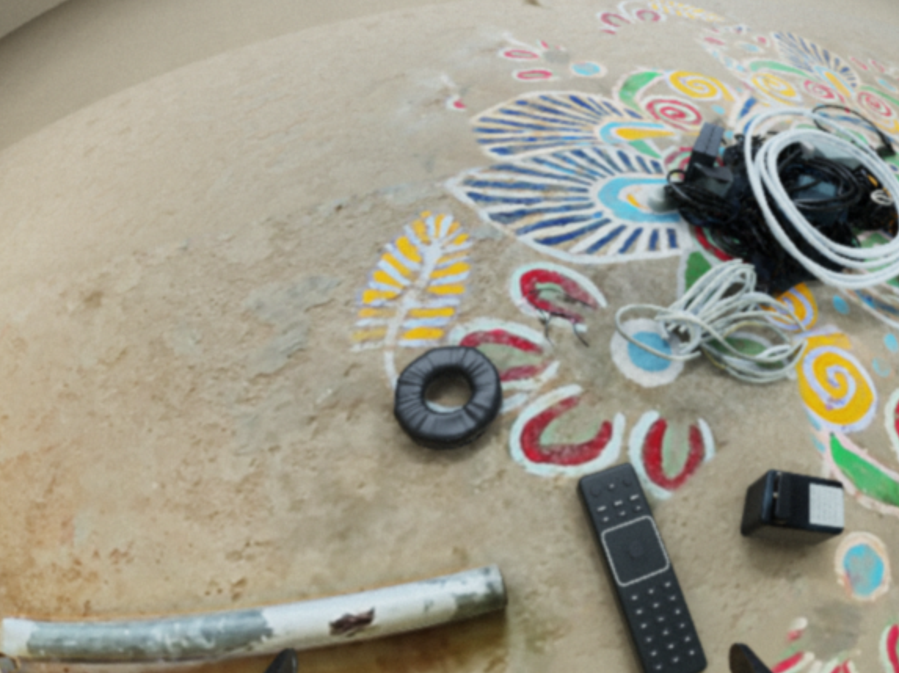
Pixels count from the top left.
1. Project the fingertip-to-black adapter vector onto the approach axis: how long is it? Give it in cm.
16.8 cm
2. Is point (411, 378) at a distance of less than 45 cm from the tips of the gripper fingers?
yep
3. How far away along the pointing direction is the black remote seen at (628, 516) from the gripper fingertips? Give it in cm.
18.7 cm
4. The long cylinder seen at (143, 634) within 20 cm of the fingers' ends?
nope
5. Give the lateral move that would center the gripper on the black adapter. Give it in cm.
18.9 cm right
6. Is point (400, 626) inside 50 cm of the manipulator's finger tips?
yep
7. How far must the end effector move forward until its tips are level with point (278, 623)? Give it in cm.
11.5 cm
8. Across and up/down, how far is point (278, 623) from where the TCP is pointing? Give it in cm.
13.9 cm left and 16.3 cm down
